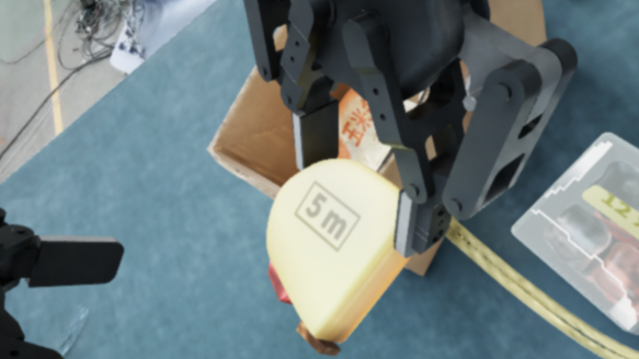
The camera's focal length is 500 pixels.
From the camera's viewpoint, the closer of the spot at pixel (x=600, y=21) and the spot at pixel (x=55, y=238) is the spot at pixel (x=55, y=238).
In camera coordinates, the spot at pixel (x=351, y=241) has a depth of 21.6 cm.
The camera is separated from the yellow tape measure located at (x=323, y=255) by 22.0 cm.
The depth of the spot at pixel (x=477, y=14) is 14.4 cm.
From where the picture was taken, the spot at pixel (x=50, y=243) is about 21.2 cm away.
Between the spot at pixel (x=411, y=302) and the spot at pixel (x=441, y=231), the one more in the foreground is the spot at pixel (x=441, y=231).
